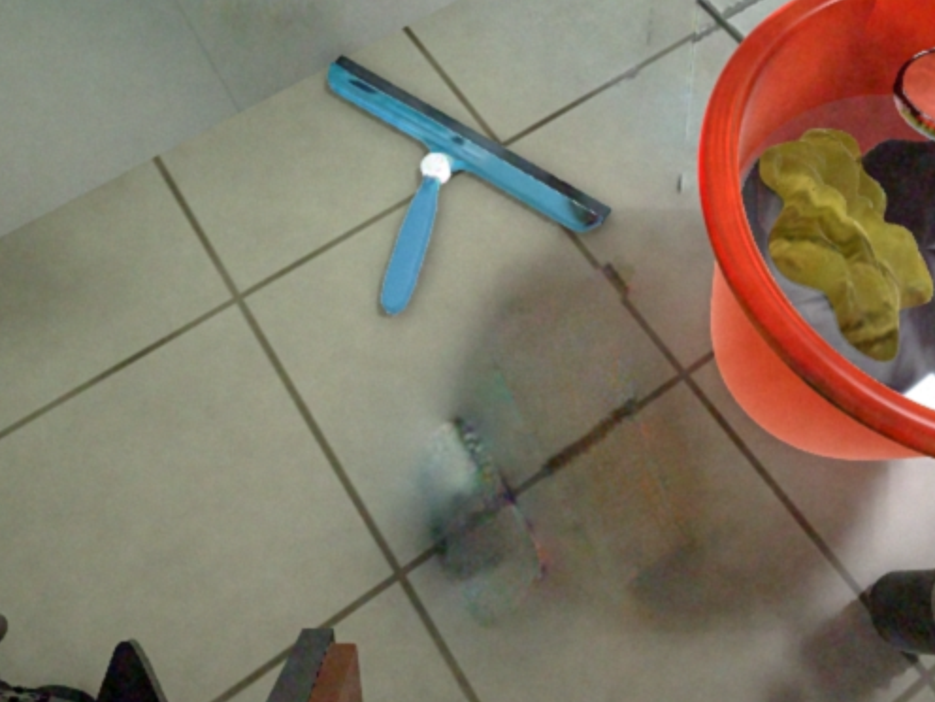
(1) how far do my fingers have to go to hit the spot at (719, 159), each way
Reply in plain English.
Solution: Move 8.4 cm to the right, 1.0 cm up and 36.8 cm forward.
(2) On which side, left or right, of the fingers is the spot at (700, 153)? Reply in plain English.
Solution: I'm going with right.
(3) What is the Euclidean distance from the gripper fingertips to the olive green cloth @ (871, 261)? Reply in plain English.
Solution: approx 43.7 cm
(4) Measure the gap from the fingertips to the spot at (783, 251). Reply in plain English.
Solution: 44.3 cm from the fingertips.
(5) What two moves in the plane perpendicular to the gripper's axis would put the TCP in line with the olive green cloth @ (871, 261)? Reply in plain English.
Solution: To center the olive green cloth @ (871, 261) on the tool axis, the gripper moves 19.1 cm to the right and 5.7 cm down.
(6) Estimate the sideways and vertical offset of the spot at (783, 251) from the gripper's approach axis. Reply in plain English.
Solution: To line the gripper up with the spot at (783, 251) in its own frame, it should move 14.3 cm to the right and 5.8 cm down.
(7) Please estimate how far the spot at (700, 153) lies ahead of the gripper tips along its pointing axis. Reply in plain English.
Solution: About 37.9 cm, forward only.
